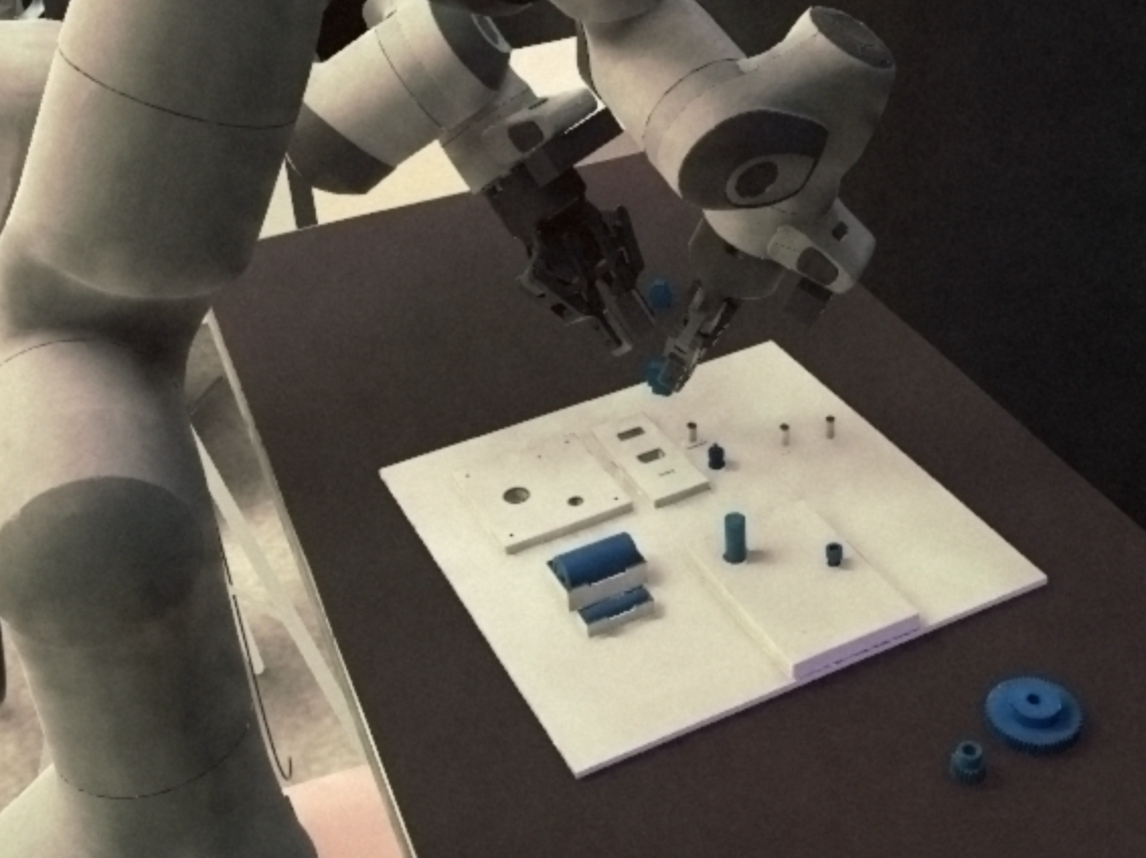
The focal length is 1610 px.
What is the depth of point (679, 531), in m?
1.25
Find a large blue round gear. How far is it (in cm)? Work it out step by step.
Position in the image: (1033, 713)
Opposite edges: (986, 707), (1080, 726)
Apparent span = sqrt((1080 - 986)**2 + (726 - 707)**2) = 96 px
Physical span ~ 6.0 cm
Distance = focal length * physical span / apparent span = 1610 * 6.0 / 96 = 100.6 cm
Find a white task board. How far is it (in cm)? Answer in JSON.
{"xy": [776, 460], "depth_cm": 132.4}
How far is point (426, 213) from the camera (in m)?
1.77
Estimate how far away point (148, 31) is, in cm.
67.6
